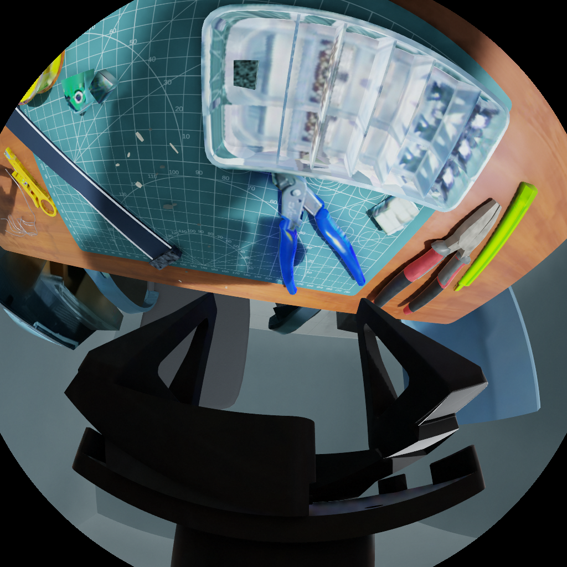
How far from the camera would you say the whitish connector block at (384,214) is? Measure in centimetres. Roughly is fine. Roughly 12 cm
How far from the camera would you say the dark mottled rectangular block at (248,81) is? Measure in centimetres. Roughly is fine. Roughly 6 cm
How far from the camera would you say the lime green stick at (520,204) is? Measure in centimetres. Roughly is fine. Roughly 9 cm
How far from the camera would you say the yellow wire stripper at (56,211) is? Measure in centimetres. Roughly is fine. Roughly 12 cm
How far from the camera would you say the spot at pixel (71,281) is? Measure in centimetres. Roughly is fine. Roughly 43 cm
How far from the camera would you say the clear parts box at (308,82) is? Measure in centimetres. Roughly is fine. Roughly 6 cm
